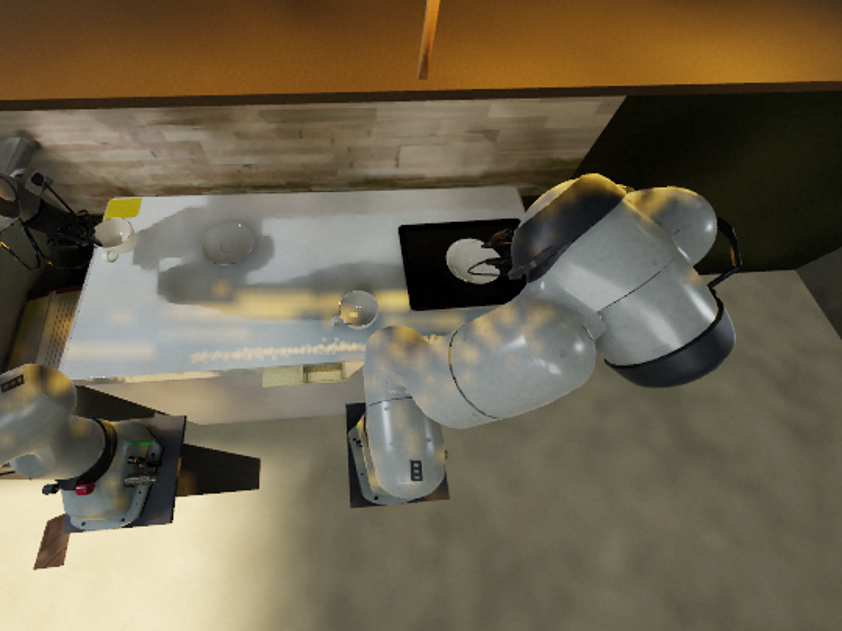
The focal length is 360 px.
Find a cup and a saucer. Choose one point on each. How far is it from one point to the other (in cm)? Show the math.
Cup: pixel (363, 310), depth ≈ 100.5 cm
Saucer: pixel (227, 235), depth ≈ 110.1 cm
Offset in the image plane ≈ 48.2 cm
Depth offset = 110.1 - 100.5 = 9.6 cm
Distance = √(offset in the image plane² + depth offset²) = √(48.2² + 9.6²) = 49.1 cm
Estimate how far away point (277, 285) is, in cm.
104.2
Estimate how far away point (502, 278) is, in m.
1.070
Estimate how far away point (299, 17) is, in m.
0.653
